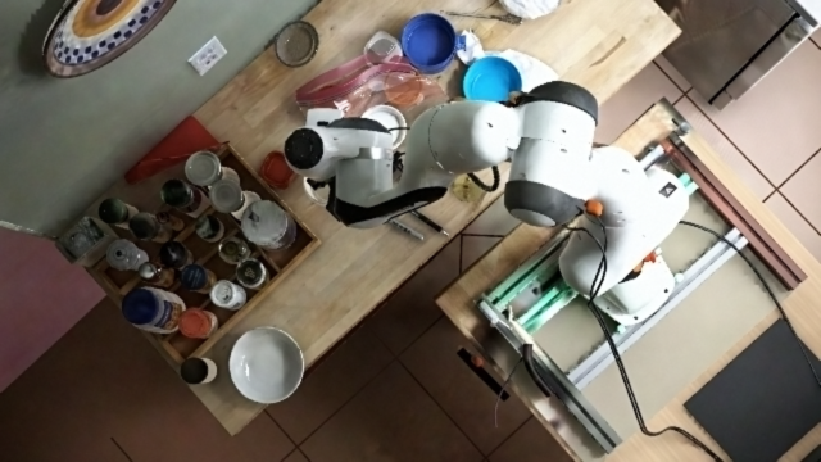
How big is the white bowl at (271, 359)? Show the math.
Physical size ≈ 14.9 cm
Opposite edges: (238, 337), (293, 392)
Apparent size = √((293 - 238)² + (392 - 337)²) = 78 px
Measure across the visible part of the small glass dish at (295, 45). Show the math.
Physical size ≈ 9.8 cm
Opposite edges: (279, 61), (314, 27)
Apparent size = √((314 - 279)² + (61 - 27)²) = 49 px
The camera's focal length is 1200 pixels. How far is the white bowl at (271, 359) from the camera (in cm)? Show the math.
Distance from the camera = focal length × physical size / apparent size = 1200 × 14.9 / 78 = 229.2 cm
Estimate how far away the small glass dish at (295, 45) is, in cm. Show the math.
Distance from the camera = focal length × physical size / apparent size = 1200 × 9.8 / 49 = 240.0 cm
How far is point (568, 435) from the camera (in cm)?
235.1
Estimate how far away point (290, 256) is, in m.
2.36
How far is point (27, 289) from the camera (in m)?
3.29
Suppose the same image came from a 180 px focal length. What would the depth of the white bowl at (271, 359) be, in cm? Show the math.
Distance from the camera = focal length × physical size / apparent size = 180 × 14.9 / 78 = 34.4 cm
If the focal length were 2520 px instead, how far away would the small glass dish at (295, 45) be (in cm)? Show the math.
Distance from the camera = focal length × physical size / apparent size = 2520 × 9.8 / 49 = 504.0 cm
